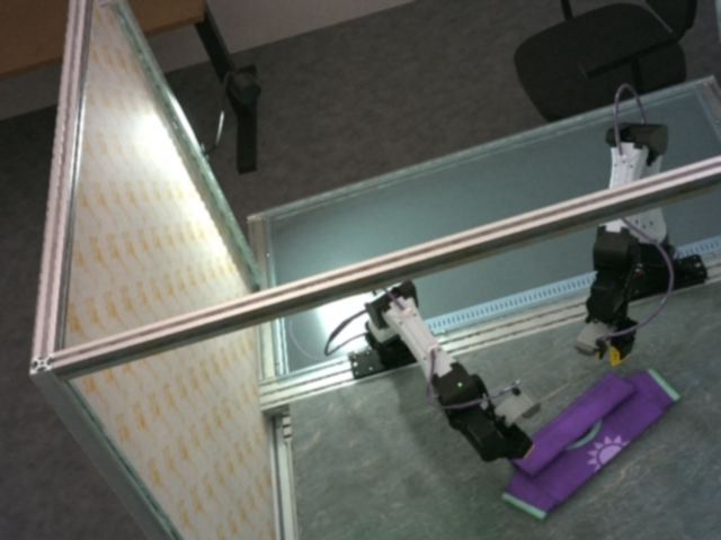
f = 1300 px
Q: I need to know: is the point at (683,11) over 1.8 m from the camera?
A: Yes
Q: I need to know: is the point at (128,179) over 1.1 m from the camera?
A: Yes
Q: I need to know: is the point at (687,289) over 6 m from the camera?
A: No
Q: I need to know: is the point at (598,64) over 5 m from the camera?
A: No
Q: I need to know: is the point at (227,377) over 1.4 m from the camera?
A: Yes
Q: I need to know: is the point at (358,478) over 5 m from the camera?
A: No
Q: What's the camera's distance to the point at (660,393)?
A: Maybe 2.62 m.
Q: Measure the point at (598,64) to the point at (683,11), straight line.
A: Straight line: 0.32 m.
